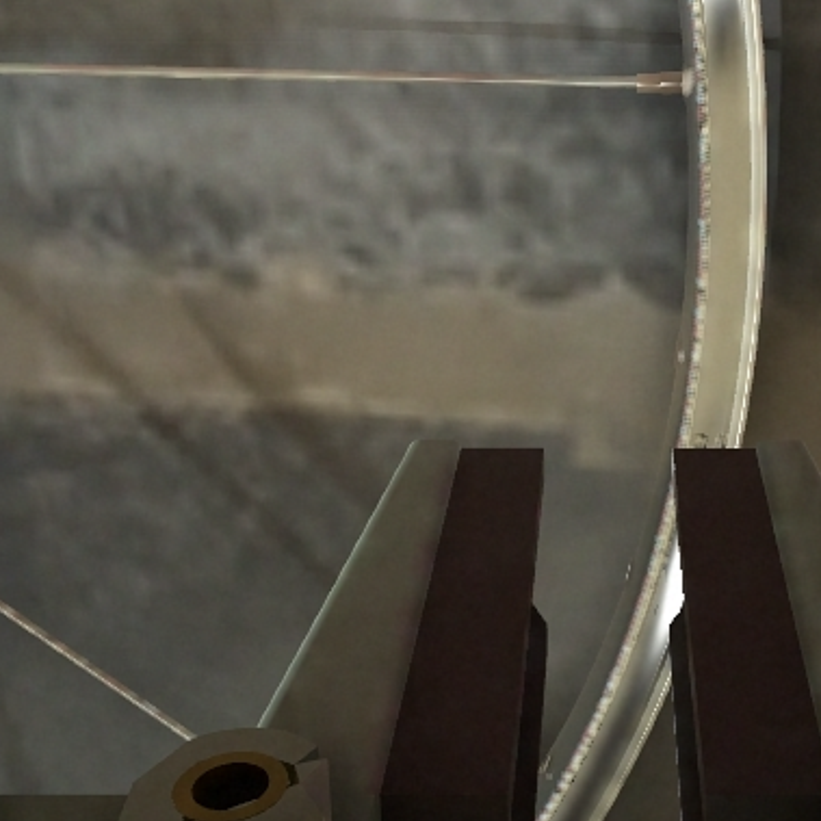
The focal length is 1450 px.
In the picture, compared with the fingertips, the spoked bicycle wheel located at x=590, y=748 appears lower.
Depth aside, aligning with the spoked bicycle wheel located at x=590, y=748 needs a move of 0.004 m left and 0.124 m down.
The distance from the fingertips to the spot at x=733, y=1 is 0.144 m.
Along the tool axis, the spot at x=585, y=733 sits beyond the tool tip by 0.145 m.
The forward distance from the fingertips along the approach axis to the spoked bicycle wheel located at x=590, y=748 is 0.144 m.
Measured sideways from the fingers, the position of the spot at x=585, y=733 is 0.005 m left.
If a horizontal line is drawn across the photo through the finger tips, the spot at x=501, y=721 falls below it.
